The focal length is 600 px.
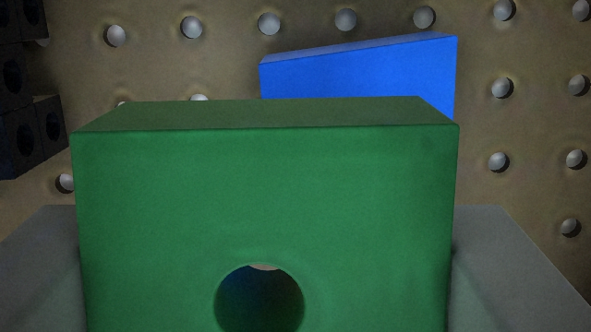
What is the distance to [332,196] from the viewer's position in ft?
0.31

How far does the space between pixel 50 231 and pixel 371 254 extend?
0.188ft

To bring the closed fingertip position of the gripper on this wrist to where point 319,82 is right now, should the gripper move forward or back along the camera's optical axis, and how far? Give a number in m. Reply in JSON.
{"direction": "forward", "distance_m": 0.043}

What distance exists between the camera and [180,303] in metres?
0.10

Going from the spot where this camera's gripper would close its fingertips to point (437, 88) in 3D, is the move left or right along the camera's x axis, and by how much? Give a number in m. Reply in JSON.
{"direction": "right", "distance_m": 0.044}

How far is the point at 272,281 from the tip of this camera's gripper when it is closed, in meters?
0.008

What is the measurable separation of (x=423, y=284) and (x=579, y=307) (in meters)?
0.03

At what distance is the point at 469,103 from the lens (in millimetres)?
201

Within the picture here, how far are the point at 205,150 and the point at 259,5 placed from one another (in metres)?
0.11

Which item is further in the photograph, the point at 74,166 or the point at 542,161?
the point at 542,161

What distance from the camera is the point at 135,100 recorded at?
201 millimetres

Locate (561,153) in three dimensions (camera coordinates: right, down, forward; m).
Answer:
(0.091, -0.004, 0.205)

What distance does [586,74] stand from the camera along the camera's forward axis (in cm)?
19.8

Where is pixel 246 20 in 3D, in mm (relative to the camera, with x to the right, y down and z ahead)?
(-16, -47, 194)

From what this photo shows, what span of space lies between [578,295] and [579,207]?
0.459 ft

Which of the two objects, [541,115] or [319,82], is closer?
[319,82]

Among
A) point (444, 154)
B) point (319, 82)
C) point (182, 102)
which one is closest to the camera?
point (444, 154)

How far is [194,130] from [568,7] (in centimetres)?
15.1

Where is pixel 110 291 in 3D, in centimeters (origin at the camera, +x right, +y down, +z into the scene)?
(-3.1, 2.1, 10.0)

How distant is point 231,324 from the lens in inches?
4.16

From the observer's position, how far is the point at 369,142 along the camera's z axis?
0.306 feet

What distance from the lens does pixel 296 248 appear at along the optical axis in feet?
0.32

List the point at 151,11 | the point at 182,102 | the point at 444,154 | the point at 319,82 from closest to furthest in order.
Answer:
the point at 444,154, the point at 182,102, the point at 319,82, the point at 151,11

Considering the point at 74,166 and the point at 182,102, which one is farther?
the point at 182,102

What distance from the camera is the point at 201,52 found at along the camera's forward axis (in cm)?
19.7

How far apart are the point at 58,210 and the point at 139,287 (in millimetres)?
30

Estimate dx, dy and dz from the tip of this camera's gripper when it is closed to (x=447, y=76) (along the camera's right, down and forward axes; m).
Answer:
(0.047, -0.042, 0.042)
